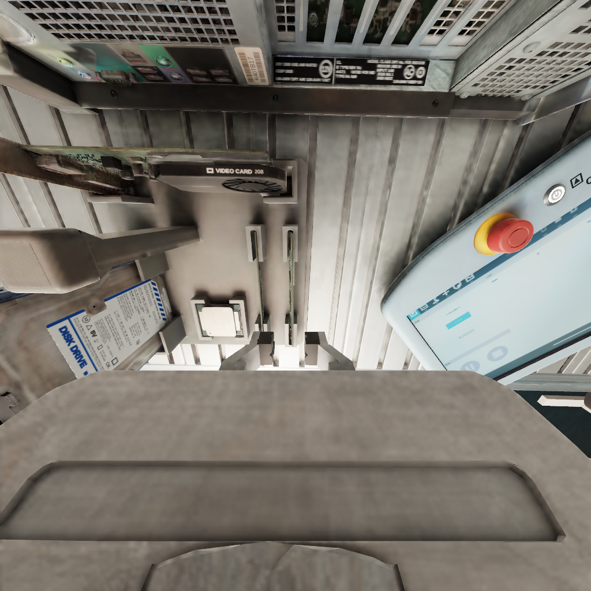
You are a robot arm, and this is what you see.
(1) I wonder if the green ram located at [292, 265] is further away from the camera than the silver cpu located at [217, 326]. (yes/no)
Solution: no
(2) Distance from camera to pixel [184, 118]: does it exceed 110 mm? (yes/no)
Solution: yes
(3) Along the optical axis, what's the offset from pixel [18, 277] to pixel [572, 40]?
Solution: About 20 mm.
(4) Estimate how far from the lens pixel [252, 265] is.
Solution: Estimated at 228 mm.
